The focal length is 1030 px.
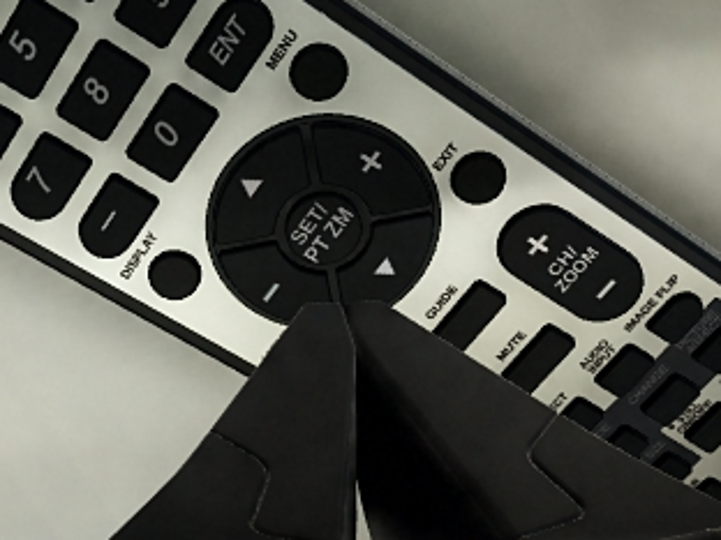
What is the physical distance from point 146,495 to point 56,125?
79 millimetres

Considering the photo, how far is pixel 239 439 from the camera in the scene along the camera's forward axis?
7.5 centimetres

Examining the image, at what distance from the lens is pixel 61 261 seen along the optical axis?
132mm

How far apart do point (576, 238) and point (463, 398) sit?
6.1cm

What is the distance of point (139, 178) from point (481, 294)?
0.048 metres

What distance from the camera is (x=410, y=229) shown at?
0.441 feet

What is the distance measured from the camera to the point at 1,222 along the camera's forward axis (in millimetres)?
129

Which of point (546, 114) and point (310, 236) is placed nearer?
point (310, 236)

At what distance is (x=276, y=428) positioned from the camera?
77 mm

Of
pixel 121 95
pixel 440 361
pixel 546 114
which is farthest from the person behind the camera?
pixel 546 114

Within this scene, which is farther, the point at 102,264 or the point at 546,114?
the point at 546,114

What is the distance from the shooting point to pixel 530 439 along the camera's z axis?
0.075m

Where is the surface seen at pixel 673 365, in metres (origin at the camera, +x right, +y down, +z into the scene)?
(0.044, 0.014, 0.151)

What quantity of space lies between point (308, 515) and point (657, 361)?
0.096 m

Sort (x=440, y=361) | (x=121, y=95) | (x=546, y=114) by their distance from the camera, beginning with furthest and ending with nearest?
(x=546, y=114), (x=121, y=95), (x=440, y=361)

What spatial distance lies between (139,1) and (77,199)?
0.027 metres

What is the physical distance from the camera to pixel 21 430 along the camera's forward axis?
6.64 inches

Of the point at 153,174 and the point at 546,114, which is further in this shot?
the point at 546,114

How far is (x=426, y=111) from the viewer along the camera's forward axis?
0.424ft

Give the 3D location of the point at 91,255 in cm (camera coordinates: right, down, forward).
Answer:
(-3.5, -0.2, 13.2)

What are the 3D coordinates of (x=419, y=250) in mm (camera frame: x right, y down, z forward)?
(8, -3, 136)

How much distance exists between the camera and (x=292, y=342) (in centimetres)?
9.6

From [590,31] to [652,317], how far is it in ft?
0.135
